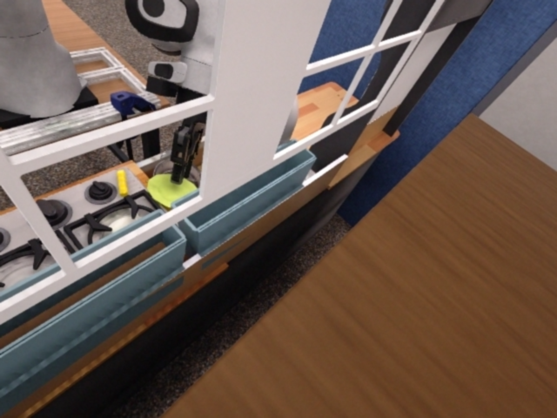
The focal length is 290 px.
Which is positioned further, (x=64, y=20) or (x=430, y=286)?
(x=64, y=20)

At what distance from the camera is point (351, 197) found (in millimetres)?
1232

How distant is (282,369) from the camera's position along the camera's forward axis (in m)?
0.231

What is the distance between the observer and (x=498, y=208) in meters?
0.437

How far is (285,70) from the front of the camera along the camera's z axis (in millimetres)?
241

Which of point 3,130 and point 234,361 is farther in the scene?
point 3,130

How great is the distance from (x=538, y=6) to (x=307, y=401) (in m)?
0.886

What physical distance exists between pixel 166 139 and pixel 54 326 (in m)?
1.207

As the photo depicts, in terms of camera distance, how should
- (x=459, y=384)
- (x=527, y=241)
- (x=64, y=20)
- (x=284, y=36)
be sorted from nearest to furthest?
(x=284, y=36) → (x=459, y=384) → (x=527, y=241) → (x=64, y=20)

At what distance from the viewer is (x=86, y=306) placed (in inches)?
11.11

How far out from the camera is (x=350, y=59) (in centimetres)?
31.5

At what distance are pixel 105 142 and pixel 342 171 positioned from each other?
63.5 centimetres

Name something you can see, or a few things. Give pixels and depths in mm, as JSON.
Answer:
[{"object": "stove knob", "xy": [103, 188], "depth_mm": 494}]

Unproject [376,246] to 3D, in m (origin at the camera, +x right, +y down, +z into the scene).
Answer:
(0.110, 0.042, 0.330)

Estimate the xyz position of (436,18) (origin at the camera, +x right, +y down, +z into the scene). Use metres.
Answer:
(0.234, -0.281, 0.435)

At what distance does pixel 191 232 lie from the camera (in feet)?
1.228

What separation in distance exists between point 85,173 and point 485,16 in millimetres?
1348

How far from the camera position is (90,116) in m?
0.595
